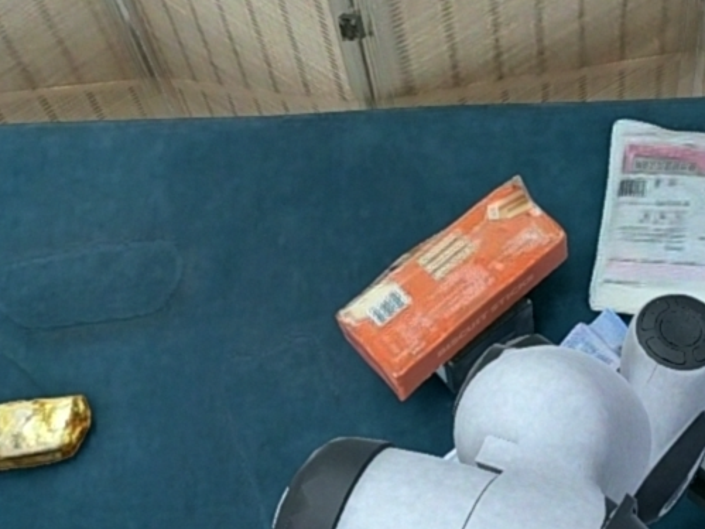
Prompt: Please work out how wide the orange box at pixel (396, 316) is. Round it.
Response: 0.1 m

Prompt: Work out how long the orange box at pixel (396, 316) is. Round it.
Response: Maybe 0.2 m.

